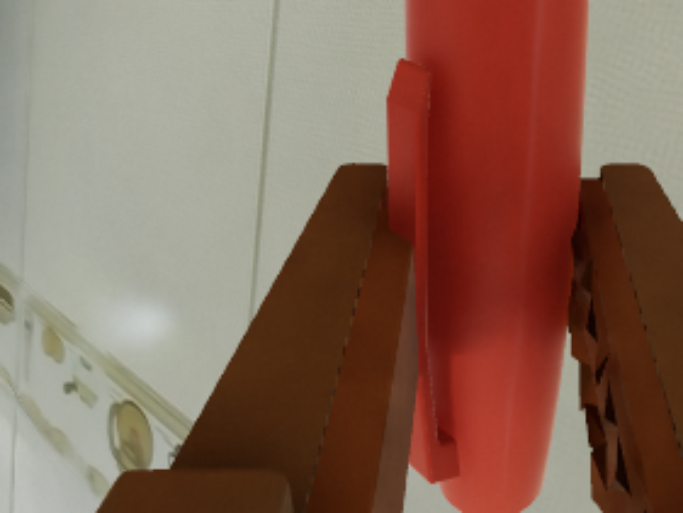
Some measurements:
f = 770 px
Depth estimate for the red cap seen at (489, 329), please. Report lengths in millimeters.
60 mm
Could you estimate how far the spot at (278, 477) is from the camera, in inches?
1.4 in
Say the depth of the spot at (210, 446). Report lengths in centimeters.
4.2 cm
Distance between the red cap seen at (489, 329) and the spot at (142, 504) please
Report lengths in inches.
1.3 in
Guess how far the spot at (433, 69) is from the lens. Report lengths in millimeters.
51 mm
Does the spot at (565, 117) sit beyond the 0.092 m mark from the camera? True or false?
False
